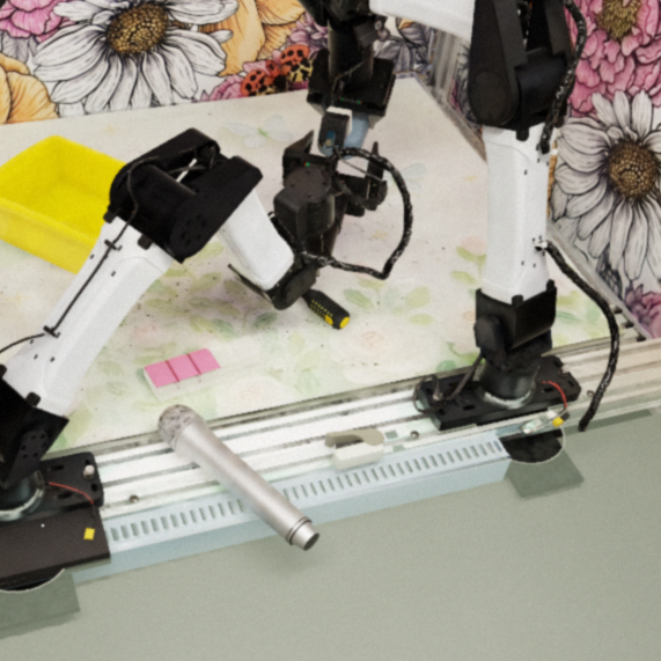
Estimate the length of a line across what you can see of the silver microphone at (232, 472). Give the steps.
Physical size ≈ 23.2 cm
Opposite edges: (163, 412), (314, 543)
Size in pixels = sqrt((314 - 163)^2 + (543 - 412)^2) = 200 px
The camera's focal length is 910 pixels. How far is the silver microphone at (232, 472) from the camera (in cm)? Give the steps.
Depth = focal length * physical size / size in pixels = 910 * 23.2 / 200 = 105.6 cm
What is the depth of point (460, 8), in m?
0.925
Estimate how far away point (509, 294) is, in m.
1.023
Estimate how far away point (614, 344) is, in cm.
108.9
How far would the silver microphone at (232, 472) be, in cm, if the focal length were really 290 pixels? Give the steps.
Depth = focal length * physical size / size in pixels = 290 * 23.2 / 200 = 33.6 cm
